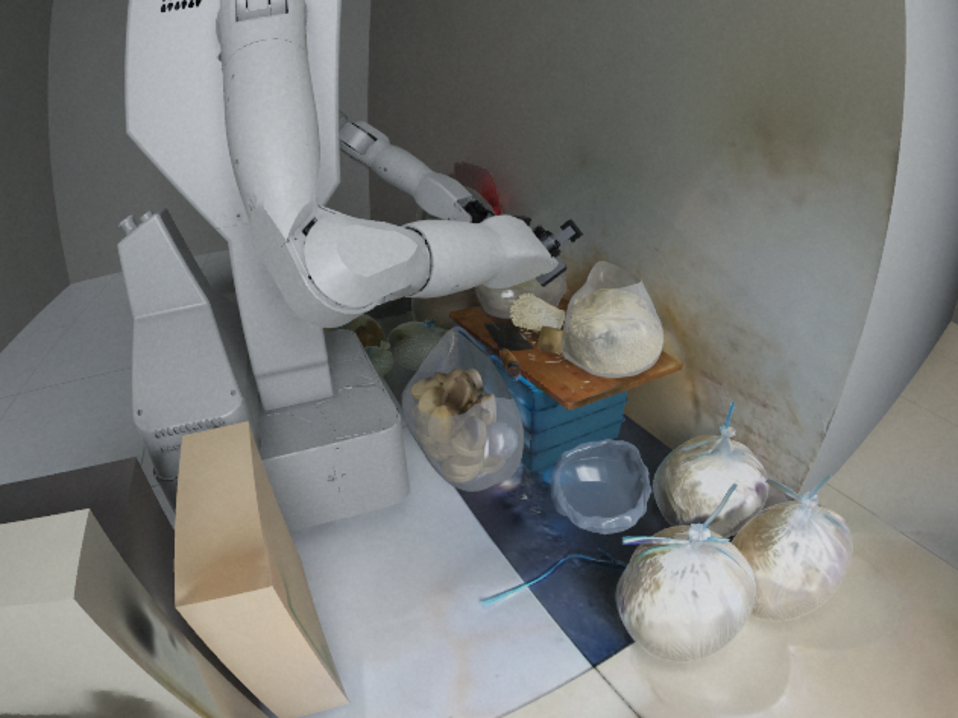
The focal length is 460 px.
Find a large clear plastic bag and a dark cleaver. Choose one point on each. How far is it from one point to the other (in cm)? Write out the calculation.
Large clear plastic bag: at (618, 333), depth ≈ 91.1 cm
Dark cleaver: at (512, 340), depth ≈ 112.7 cm
Difference in the image plane ≈ 21.9 cm
Depth difference = 112.7 − 91.1 = 21.6 cm
Distance = √(difference in the image plane² + depth difference²) = √(21.9² + 21.6²) = 30.8 cm
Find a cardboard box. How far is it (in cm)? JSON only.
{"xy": [225, 478], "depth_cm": 50.9}
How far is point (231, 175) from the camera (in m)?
0.635
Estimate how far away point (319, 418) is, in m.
0.817
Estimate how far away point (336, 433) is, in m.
0.780
